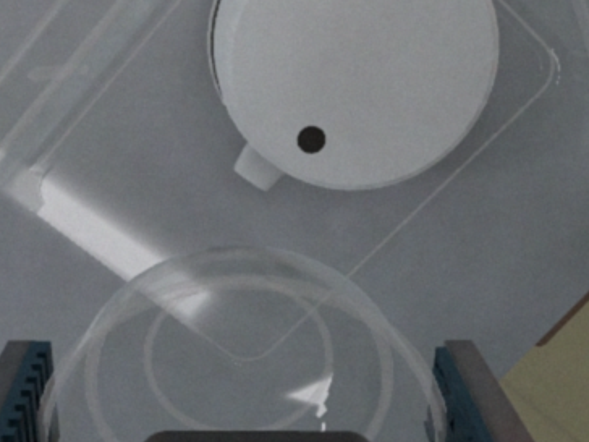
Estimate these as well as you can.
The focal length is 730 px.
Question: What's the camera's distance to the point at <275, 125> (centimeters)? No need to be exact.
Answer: 22 centimeters

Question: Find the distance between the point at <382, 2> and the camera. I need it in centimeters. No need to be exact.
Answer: 21 centimeters

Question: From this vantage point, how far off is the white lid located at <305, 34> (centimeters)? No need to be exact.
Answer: 21 centimeters

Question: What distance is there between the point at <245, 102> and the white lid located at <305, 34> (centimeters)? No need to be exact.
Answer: 3 centimeters

